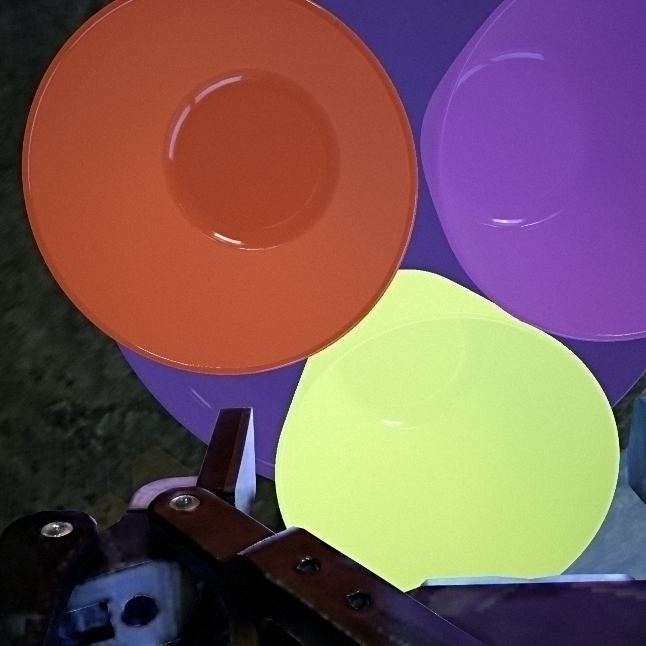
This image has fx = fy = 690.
How much distance lies between the spot at (233,633) and the orange cup at (247,182), point to point? In centimetres, please. Leave out the unit. -> 14.8
checking depth order, the spot at (369,616) or the spot at (248,456) nearer the camera? -> spot at (369,616)
Work out how far the spot at (233,633) is from the camera's viewpoint. In centimetres, please. Leave out the unit. -> 9.4
How far away from the viewer does the orange cup at (247,182) sit? In centimetres, please. Leave out the unit. -> 21.5
Checking: how far is the spot at (228,486) from my camera right now? In centimetres, please. Leave out the unit. -> 11.9
Find out if the spot at (39,574) is farther than 7cm from the camera
True or false? -> true
Tell me the distance between the spot at (248,456) and the spot at (147,583). In centimetres, please. Leave out the unit. -> 4.0
Estimate how far from the lens the spot at (147,583) is. In centimetres, please. Leave out the unit. -> 10.5
